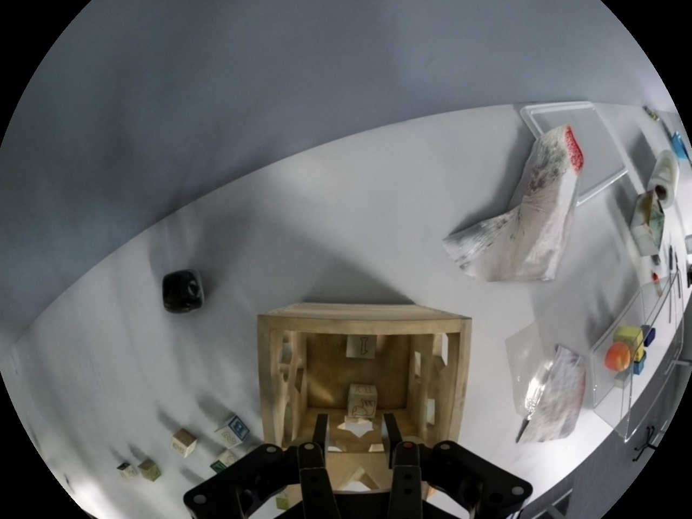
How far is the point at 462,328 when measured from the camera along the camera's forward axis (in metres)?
0.145

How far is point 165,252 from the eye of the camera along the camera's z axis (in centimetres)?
30.0

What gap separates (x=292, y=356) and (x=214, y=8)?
0.278 metres

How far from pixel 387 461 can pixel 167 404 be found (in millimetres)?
360

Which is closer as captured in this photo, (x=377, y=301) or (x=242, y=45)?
(x=242, y=45)

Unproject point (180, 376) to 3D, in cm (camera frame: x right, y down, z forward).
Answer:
(-23.8, 16.8, 28.0)

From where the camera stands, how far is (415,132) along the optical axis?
1.027 ft

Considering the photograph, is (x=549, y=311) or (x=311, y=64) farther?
(x=549, y=311)

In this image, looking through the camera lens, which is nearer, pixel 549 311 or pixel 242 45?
pixel 242 45

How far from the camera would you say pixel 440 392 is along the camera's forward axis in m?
0.164

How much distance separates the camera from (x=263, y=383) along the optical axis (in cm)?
14.4

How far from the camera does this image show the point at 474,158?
30.8cm

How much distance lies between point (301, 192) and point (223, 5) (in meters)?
0.233

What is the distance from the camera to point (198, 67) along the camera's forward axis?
0.418 feet

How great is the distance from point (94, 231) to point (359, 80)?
1.308ft

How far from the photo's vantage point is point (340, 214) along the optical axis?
301 millimetres

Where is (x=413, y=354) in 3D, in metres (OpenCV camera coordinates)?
(0.075, 0.105, 0.256)
